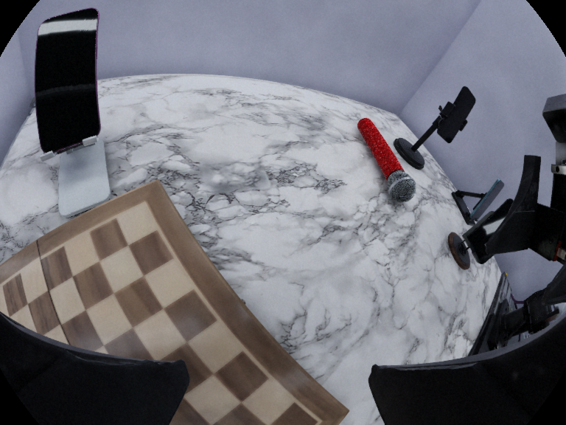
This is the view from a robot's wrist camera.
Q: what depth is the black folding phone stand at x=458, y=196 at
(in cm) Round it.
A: 54
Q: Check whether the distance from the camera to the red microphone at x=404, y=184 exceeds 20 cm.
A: Yep.
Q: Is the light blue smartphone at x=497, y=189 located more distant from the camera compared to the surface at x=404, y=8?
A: Yep.
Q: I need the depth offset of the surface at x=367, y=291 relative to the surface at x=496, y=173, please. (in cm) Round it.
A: -24
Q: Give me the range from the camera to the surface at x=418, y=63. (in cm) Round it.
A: 55
